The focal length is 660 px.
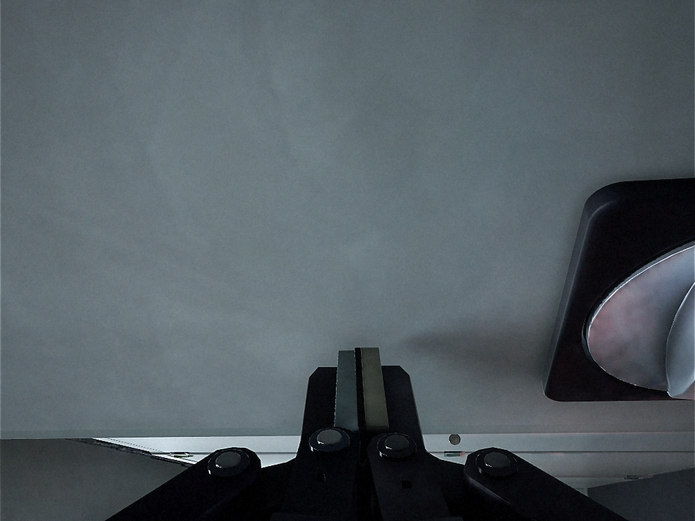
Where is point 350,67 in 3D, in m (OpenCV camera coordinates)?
(0.001, -0.032, 0.108)

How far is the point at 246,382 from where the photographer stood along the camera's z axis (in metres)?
0.198

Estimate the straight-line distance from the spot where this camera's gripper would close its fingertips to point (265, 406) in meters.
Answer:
0.050

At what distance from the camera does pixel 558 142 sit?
0.392 ft

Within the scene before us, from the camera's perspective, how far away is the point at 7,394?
21.0 cm

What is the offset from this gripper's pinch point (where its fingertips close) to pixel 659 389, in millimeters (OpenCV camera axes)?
(83, 4, 9)

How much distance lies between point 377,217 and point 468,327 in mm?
48

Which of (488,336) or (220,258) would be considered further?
(488,336)

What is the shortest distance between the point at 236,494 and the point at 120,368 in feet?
0.299

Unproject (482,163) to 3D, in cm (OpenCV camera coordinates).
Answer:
(2.5, -1.8, 12.4)

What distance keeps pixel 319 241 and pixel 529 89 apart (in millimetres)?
55

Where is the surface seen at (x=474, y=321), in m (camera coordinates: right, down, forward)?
(0.032, 0.015, 0.167)

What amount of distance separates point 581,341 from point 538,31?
8.8cm

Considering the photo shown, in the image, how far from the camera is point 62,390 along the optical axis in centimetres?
20.6

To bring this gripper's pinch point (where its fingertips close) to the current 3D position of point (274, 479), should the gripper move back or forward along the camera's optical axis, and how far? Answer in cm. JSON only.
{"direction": "back", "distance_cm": 4.7}

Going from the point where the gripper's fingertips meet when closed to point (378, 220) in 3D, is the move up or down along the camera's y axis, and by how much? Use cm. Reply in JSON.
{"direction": "up", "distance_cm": 4.0}

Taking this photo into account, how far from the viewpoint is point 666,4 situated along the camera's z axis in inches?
3.84

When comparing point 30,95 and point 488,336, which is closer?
point 30,95

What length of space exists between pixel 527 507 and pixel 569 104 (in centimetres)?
6.9

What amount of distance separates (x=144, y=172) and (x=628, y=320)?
0.380 ft

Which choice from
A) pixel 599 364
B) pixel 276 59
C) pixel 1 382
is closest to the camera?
pixel 276 59

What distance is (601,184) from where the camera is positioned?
127 mm

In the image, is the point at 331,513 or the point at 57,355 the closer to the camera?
the point at 331,513

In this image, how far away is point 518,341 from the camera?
0.174 metres

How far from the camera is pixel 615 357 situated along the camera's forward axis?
0.171 metres

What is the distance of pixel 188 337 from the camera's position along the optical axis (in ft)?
0.585

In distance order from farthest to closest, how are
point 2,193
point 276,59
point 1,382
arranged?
point 1,382 → point 2,193 → point 276,59
